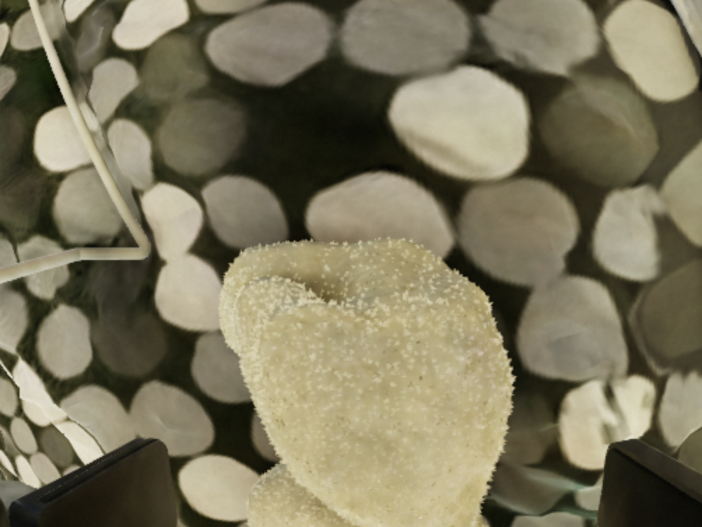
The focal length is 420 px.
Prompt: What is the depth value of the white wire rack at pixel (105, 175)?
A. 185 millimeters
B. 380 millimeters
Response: A

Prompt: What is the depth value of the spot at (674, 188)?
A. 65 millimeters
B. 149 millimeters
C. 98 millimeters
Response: B

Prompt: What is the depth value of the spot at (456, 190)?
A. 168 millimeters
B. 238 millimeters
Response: A

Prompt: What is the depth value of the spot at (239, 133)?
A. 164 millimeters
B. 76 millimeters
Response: A

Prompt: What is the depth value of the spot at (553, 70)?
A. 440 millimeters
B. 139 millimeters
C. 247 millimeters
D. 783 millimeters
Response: B

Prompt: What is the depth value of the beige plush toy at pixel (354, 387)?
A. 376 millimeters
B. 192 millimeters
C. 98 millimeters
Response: C

